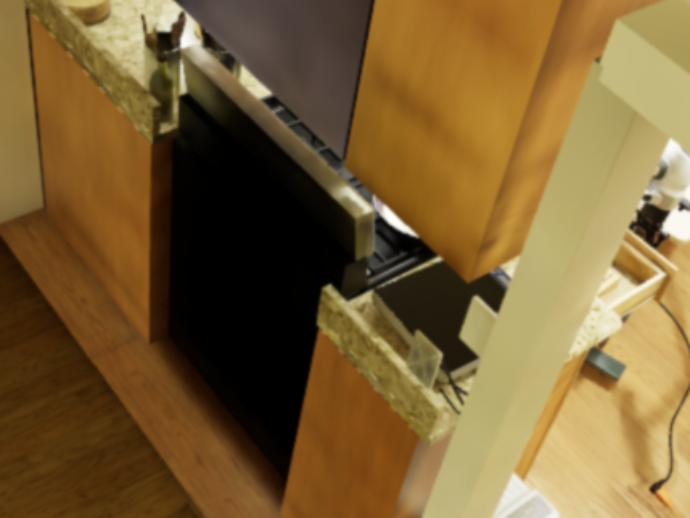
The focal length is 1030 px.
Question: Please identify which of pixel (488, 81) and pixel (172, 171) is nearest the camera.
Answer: Pixel (488, 81)

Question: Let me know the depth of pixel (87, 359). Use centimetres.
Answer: Approx. 345 cm

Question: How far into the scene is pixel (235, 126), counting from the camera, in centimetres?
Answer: Approx. 264 cm

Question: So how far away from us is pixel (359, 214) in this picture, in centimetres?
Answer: Approx. 234 cm

